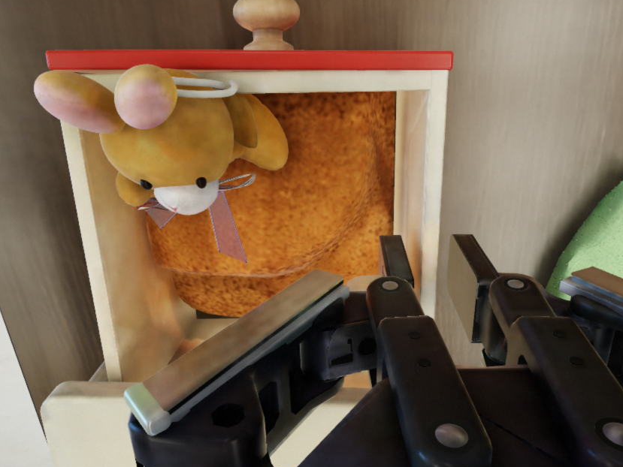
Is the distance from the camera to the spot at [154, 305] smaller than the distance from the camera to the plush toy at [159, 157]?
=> nope
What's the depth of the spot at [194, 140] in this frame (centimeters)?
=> 12.9
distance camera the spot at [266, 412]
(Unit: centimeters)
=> 10.8
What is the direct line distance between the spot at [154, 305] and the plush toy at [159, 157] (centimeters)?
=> 9.1
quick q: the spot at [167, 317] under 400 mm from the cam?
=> yep
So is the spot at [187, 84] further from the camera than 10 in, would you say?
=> nope
